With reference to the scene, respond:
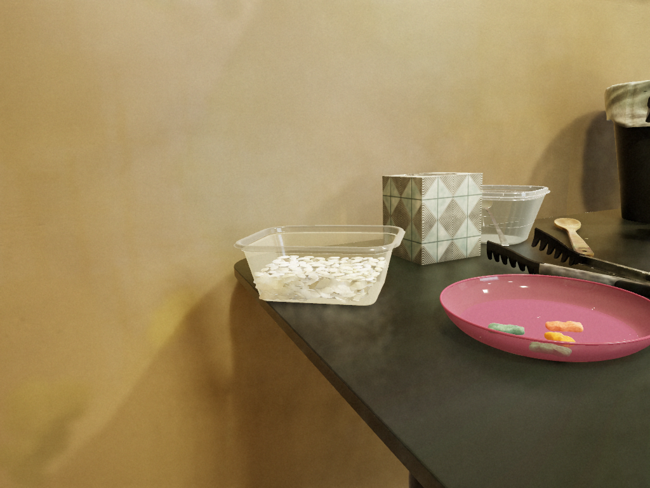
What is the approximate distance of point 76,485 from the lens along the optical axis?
74.3 centimetres

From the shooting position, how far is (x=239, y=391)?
0.826 metres

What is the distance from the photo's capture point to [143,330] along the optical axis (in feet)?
2.434

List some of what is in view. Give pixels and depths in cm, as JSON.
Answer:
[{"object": "patterned box", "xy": [416, 199], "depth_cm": 66.1}, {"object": "wooden spoon", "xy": [573, 227], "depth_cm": 86.2}]

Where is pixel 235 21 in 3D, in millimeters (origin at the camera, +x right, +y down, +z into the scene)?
(-142, -350, 716)

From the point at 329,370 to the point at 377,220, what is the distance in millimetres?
539

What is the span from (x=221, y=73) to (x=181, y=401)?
1.816 feet

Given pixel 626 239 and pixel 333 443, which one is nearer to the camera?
pixel 626 239

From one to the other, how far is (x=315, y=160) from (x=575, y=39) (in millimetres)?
662

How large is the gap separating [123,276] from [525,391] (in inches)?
24.02

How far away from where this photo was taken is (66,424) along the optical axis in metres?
0.721

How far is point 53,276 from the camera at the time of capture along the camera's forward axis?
2.225 feet

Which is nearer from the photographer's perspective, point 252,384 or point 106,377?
point 106,377

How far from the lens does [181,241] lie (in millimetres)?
741

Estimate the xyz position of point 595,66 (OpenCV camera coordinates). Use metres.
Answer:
(0.612, -0.401, 1.026)

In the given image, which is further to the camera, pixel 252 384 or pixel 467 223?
pixel 252 384

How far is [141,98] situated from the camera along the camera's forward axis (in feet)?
2.243

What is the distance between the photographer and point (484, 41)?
90.1 centimetres
